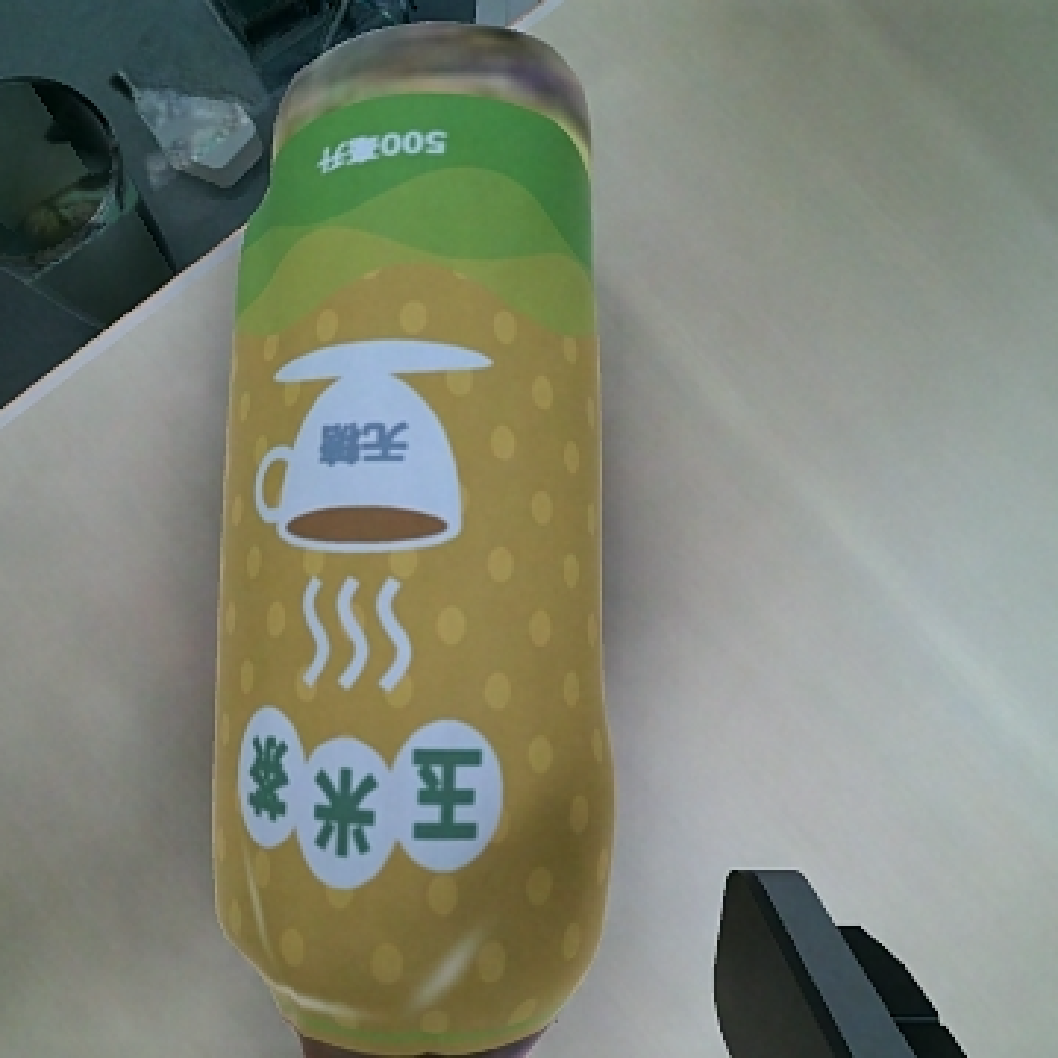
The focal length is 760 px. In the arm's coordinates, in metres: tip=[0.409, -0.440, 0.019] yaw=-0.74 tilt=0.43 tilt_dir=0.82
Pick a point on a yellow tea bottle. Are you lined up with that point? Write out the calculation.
Yellow tea bottle: pixel (383, 653)
Spot straight below the gripper: (363, 865)
Error right in the picture ≈ 0.002 m
Error up in the picture ≈ 0.029 m
Picture right, in the arm's axes = (cos(yaw), sin(yaw)) = (cos(-0.74), sin(-0.74)) = (0.738, -0.674)
Picture up, in the arm's axes = (-sin(yaw), cos(yaw)) = (0.674, 0.738)
Move = error right × picture right + error up × picture up = 0.002 × (0.738, -0.674) + 0.029 × (0.674, 0.738) = (0.021, 0.020) m
Target = tip + move = (0.409, -0.440) + (0.021, 0.020) = (0.430, -0.420) m
Distance to move = √(0.021² + 0.020²) = 0.029 m
Lined up (within 0.02 m)? 0.029 ≥ 0.02, so no
